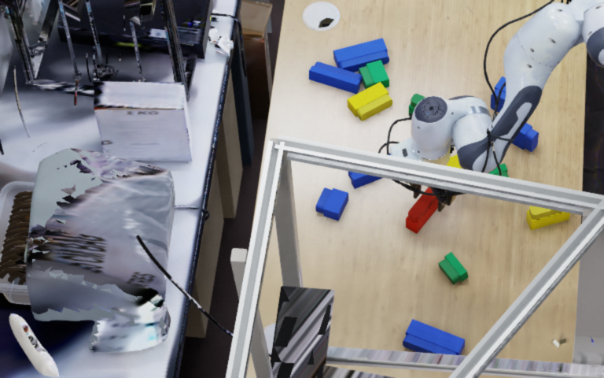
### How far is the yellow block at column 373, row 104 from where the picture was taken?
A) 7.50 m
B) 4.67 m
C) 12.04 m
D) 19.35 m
B

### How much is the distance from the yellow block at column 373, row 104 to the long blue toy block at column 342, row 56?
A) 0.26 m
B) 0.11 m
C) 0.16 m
C

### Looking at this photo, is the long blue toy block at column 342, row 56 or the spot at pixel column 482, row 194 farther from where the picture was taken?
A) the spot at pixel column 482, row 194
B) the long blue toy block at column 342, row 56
B

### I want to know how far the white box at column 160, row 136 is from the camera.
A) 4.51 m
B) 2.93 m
A

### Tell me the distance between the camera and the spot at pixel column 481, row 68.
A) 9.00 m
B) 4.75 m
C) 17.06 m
B

